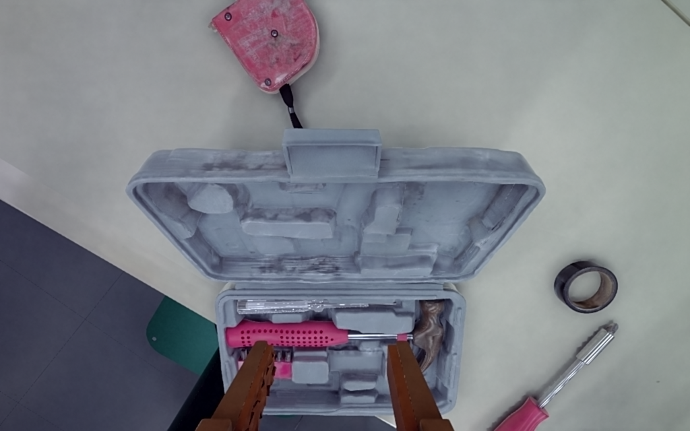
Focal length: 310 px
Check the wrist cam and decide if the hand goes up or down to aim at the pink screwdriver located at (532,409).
down
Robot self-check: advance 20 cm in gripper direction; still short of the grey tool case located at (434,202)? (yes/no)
No.
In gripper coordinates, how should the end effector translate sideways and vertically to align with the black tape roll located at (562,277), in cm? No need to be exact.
right: 18; down: 3
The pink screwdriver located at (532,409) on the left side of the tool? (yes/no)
No.
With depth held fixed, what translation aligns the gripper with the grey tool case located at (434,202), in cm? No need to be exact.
right: 6; up: 4
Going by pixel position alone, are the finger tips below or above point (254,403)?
Above.
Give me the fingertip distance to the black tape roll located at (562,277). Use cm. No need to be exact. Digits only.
23
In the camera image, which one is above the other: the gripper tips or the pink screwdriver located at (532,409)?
The gripper tips.
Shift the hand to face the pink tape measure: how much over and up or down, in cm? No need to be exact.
left: 3; up: 13
